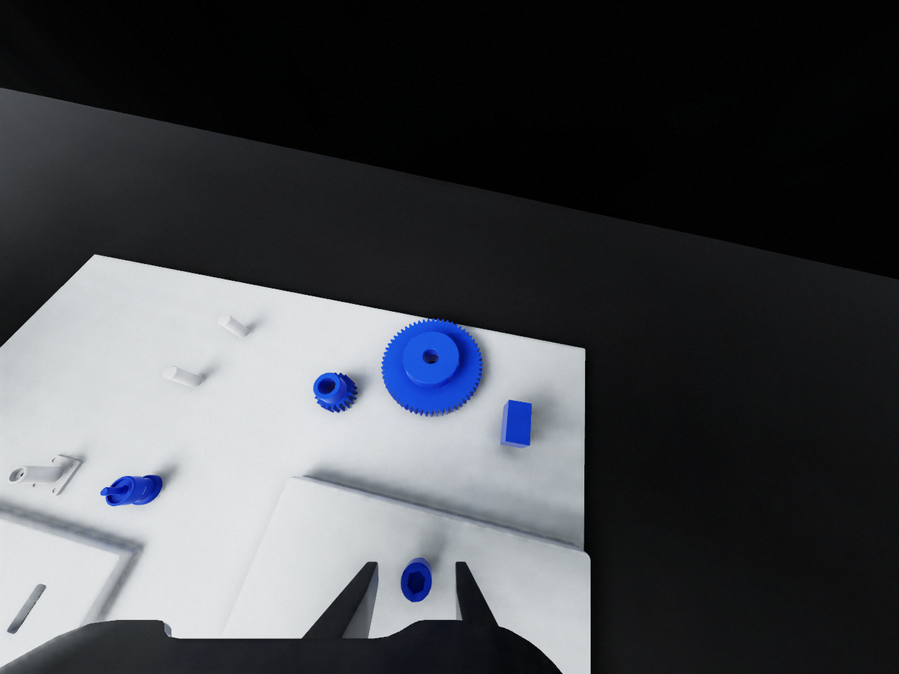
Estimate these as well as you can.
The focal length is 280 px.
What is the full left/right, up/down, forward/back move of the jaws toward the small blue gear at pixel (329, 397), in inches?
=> Left: 2.1 inches, up: 2.2 inches, forward: 1.8 inches.
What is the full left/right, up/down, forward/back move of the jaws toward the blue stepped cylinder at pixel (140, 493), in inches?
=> Left: 5.6 inches, up: 0.5 inches, forward: 1.3 inches.
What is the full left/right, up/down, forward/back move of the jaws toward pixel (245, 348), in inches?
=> Left: 4.9 inches, up: 3.2 inches, forward: 3.3 inches.
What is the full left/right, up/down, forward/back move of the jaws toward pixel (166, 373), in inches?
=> Left: 5.9 inches, up: 2.7 inches, forward: 2.2 inches.
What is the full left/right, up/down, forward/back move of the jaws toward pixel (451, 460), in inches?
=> Right: 0.5 inches, up: 0.8 inches, forward: 1.9 inches.
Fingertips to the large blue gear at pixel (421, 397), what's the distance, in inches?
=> Roughly 3.1 inches.
